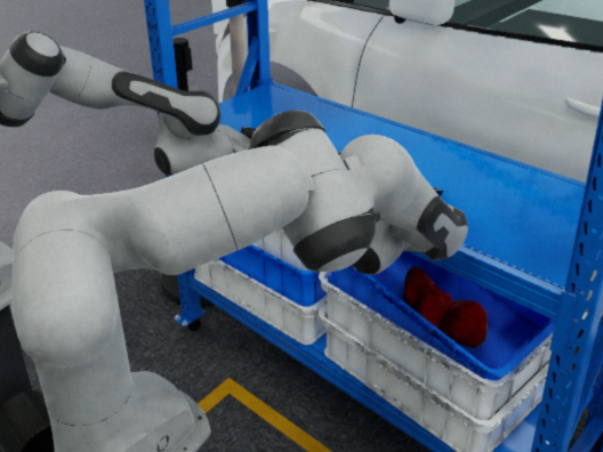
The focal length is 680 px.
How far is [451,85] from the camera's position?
7.288 feet

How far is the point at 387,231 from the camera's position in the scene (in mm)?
1225

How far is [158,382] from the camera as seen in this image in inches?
38.06

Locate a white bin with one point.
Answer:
(418, 363)

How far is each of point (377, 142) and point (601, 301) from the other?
58.2 centimetres

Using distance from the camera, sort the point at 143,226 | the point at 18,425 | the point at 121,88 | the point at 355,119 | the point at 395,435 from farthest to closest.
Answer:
the point at 395,435 → the point at 355,119 → the point at 121,88 → the point at 18,425 → the point at 143,226

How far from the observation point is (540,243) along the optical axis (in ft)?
4.549

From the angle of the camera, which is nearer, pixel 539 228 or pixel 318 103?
pixel 539 228

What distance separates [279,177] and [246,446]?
4.527 feet

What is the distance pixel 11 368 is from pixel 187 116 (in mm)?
627

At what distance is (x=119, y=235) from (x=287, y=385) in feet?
4.793

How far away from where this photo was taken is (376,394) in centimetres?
176.1

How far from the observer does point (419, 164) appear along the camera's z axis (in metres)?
1.656

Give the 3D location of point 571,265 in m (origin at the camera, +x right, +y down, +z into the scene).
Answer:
(0.458, 0.063, 1.217)

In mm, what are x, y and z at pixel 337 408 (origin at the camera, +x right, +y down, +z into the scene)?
(100, 531, 2078)

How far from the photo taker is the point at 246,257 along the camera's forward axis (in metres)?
1.911

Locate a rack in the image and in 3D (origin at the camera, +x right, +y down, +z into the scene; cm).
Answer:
(525,211), at (46.9, -3.4, 148.2)

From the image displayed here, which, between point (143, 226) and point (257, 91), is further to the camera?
point (257, 91)

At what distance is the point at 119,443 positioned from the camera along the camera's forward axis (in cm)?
86.4
